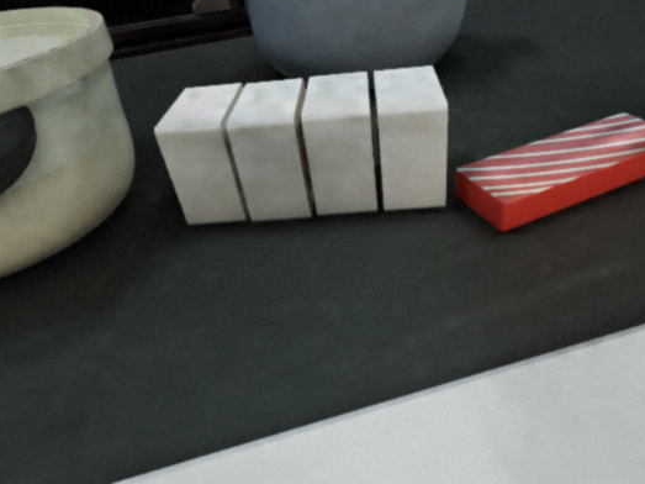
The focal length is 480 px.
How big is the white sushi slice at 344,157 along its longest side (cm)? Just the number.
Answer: 4.9
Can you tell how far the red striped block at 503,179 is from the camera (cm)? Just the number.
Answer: 15.4
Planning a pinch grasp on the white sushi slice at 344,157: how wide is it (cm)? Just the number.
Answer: 2.1
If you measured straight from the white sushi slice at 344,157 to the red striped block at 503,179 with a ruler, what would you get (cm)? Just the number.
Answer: 5.1
